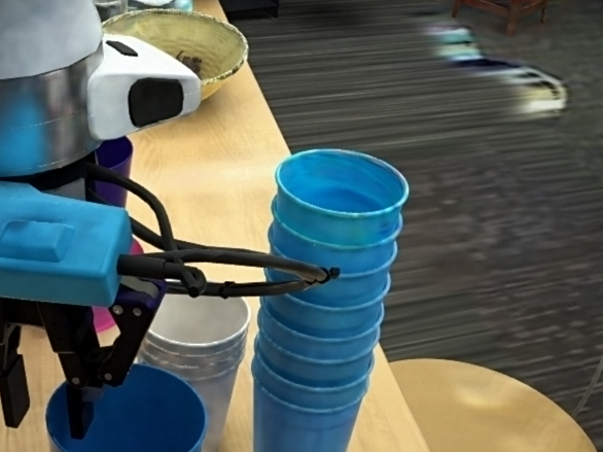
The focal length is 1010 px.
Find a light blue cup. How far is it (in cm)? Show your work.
Location: (321, 183)
Edge pixels: (276, 184), (401, 209)
Size in pixels = sqrt((401 - 276)**2 + (209 - 184)**2) = 127 px
True size ~ 7.0 cm
Distance = focal length * true size / size in pixels = 1010 * 7.0 / 127 = 55.7 cm
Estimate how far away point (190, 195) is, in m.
1.064
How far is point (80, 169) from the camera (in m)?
0.469
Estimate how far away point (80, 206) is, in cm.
41.0
